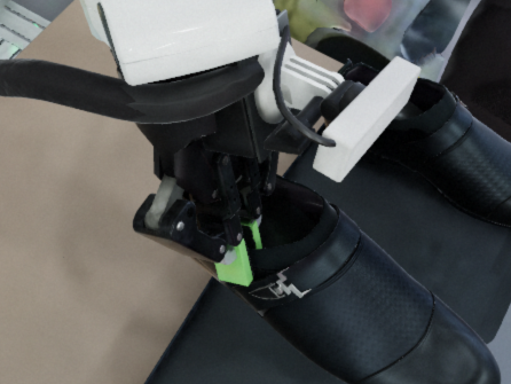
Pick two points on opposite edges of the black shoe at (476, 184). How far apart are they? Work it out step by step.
Actual size ≈ 8.1 cm
Edge pixels: (463, 212), (501, 137)
Size in the image = √((501 - 463)² + (212 - 137)²) = 84 px
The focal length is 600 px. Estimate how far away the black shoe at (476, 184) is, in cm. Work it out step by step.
Distance = focal length · actual size / size in the image = 600 · 8.1 / 84 = 57.9 cm
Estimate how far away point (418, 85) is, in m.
0.596
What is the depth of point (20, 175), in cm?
64.6
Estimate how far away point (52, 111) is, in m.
0.689
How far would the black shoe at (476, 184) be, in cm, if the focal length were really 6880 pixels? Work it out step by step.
Distance = focal length · actual size / size in the image = 6880 · 8.1 / 84 = 663.4 cm
